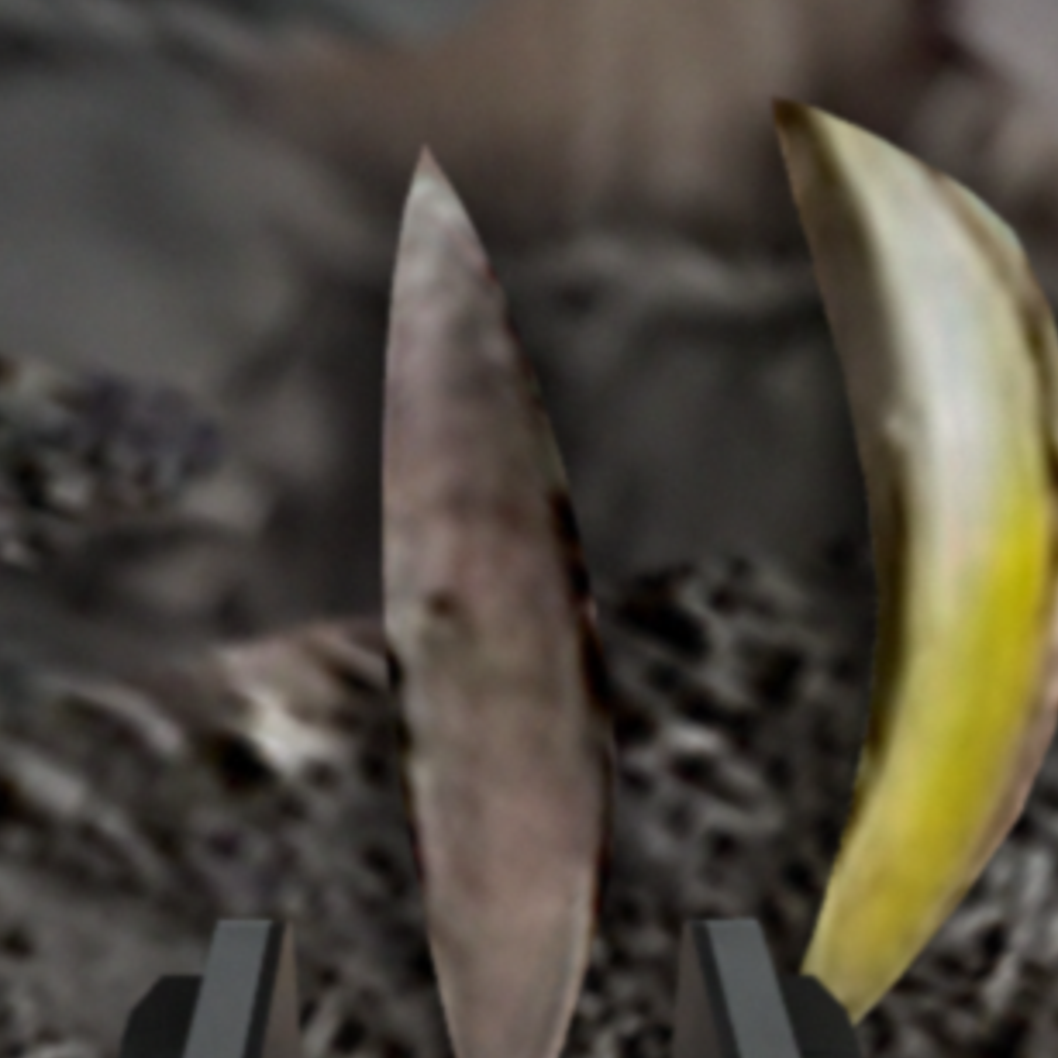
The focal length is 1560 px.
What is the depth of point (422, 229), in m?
0.15
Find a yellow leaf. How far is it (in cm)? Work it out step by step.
Position in the image: (945, 632)
Opposite edges: (924, 165), (948, 916)
Span in the image = sqrt((948 - 924)^2 + (916 - 165)^2) = 751 px
Actual span: about 9.3 cm
Distance = focal length * actual span / span in the image = 1560 * 9.3 / 751 = 19.3 cm
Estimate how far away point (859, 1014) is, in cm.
21.2
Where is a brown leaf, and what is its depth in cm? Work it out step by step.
Position in the image: (480, 725)
Opposite edges: (386, 659), (599, 636)
Span in the image = sqrt((599 - 386)^2 + (659 - 636)^2) = 214 px
Actual span: about 2.5 cm
Distance = focal length * actual span / span in the image = 1560 * 2.5 / 214 = 18.2 cm
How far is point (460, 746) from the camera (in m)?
0.19
